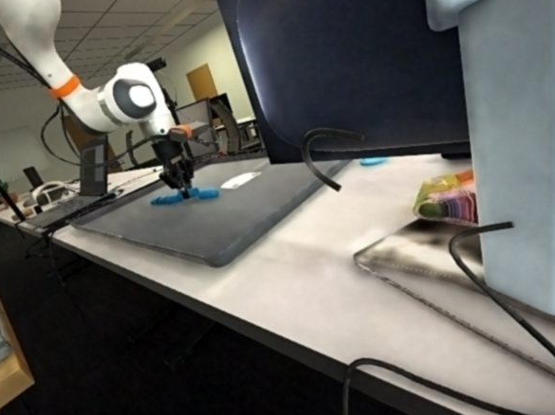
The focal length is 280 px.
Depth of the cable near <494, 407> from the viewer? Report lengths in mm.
Measured from the camera, the cable near <494, 407> is 173 millimeters away.

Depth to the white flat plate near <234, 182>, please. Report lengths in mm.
In camera coordinates, the white flat plate near <234, 182> has a depth of 854 millimeters.

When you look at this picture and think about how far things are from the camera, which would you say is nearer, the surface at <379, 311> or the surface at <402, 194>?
The nearer to the camera, of the surface at <379, 311> and the surface at <402, 194>, is the surface at <379, 311>.

